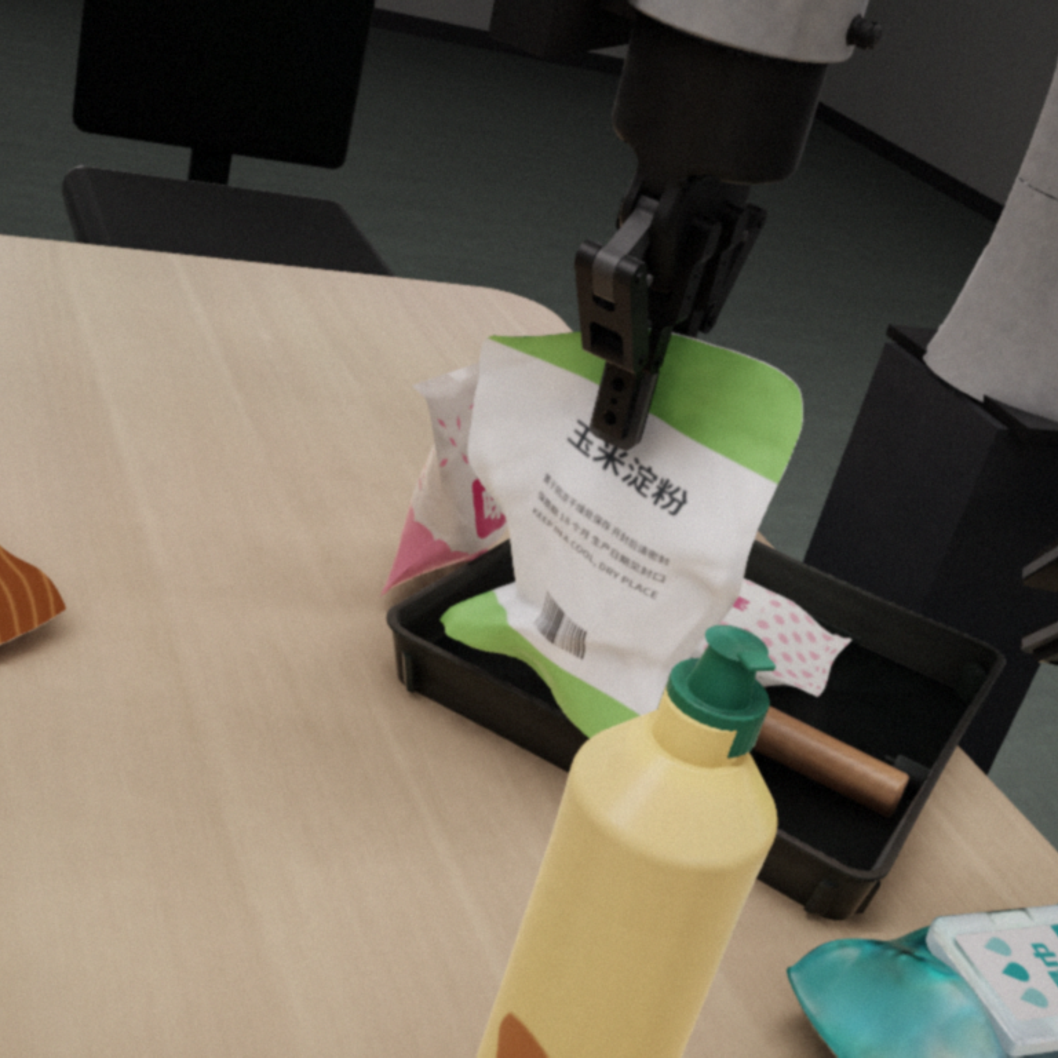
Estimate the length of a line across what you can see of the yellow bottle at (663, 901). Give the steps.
True size ≈ 5.9 cm
Edges: (542, 862), (735, 925)
Apparent size = √((735 - 542)² + (925 - 862)²) = 203 px
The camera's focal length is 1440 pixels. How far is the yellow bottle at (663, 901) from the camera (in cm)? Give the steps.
Depth = focal length · true size / apparent size = 1440 · 5.9 / 203 = 41.9 cm
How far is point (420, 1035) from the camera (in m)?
0.555
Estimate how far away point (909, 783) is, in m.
0.775
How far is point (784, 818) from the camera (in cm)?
73.2
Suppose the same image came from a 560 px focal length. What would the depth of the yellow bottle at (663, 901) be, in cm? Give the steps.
Depth = focal length · true size / apparent size = 560 · 5.9 / 203 = 16.3 cm
